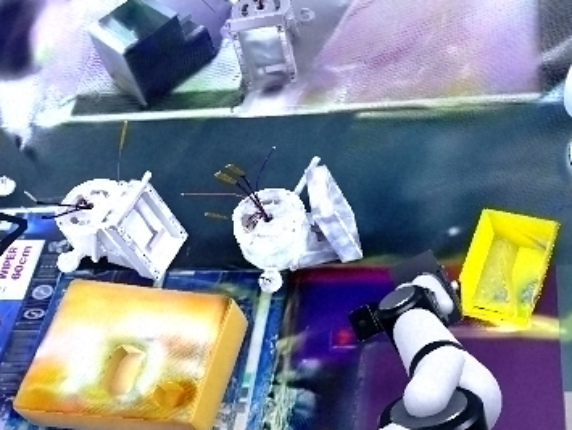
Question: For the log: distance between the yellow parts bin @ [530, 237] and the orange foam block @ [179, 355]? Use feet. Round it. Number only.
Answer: 2

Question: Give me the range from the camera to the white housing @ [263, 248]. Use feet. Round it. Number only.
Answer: 4

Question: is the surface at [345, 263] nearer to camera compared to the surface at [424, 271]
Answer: No.

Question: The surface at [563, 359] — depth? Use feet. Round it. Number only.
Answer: 4

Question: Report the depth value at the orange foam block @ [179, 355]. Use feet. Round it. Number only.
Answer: 4

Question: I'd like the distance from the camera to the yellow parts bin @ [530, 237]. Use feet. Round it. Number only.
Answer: 4

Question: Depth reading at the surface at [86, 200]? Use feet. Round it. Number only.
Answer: 5

